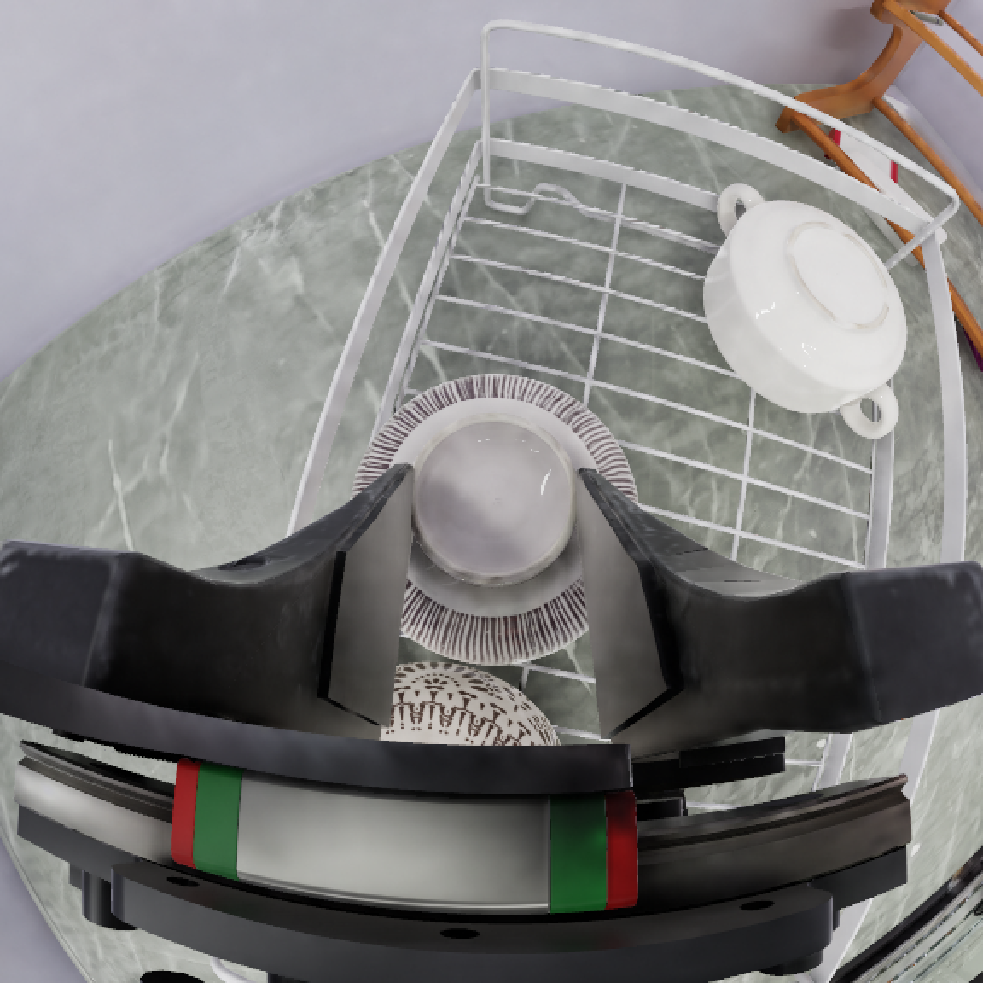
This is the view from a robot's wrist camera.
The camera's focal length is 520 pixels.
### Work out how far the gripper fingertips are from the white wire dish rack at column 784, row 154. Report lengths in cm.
22.4 cm

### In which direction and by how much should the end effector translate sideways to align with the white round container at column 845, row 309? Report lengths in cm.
15.7 cm to the right

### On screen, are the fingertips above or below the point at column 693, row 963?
above

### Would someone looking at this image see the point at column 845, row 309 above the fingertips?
yes

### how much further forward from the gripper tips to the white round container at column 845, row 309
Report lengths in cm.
8.9 cm

